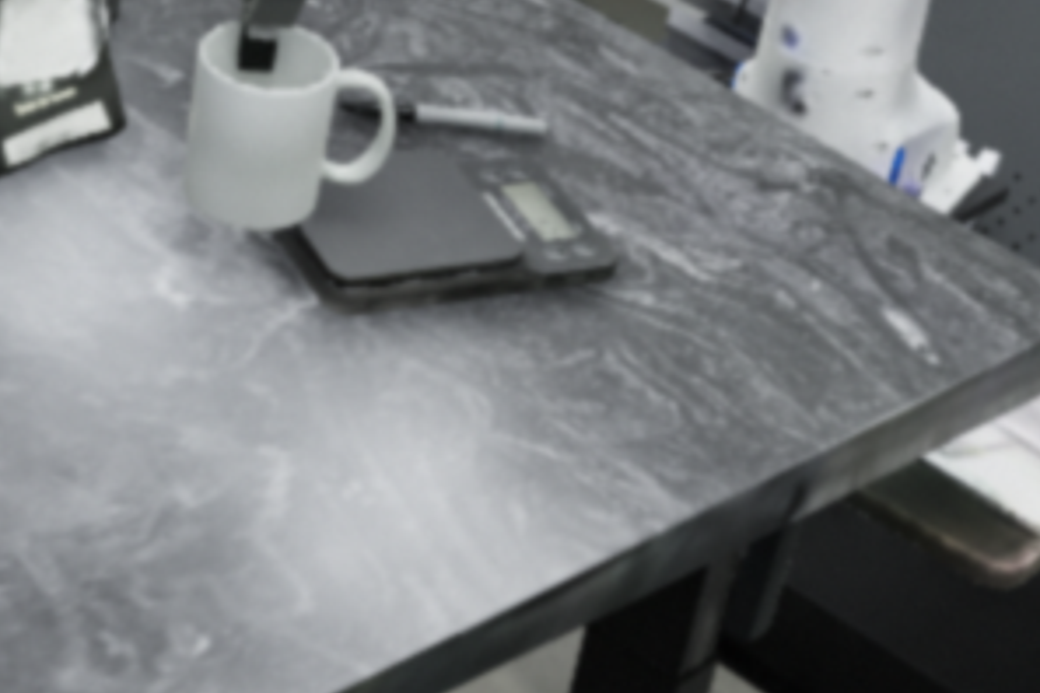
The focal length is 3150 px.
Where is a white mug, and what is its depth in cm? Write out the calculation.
Position in the image: (264, 173)
Endpoints: (189, 117), (391, 142)
Span in the image = sqrt((391 - 189)^2 + (142 - 117)^2) = 204 px
Physical span: about 12.4 cm
Distance from the camera = focal length * physical span / span in the image = 3150 * 12.4 / 204 = 191.5 cm
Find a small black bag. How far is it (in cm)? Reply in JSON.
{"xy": [50, 40], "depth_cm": 196.3}
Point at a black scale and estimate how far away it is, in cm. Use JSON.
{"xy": [355, 246], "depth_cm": 187.1}
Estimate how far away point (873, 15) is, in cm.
221.8
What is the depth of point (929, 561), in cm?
292.5
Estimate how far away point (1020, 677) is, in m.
2.796
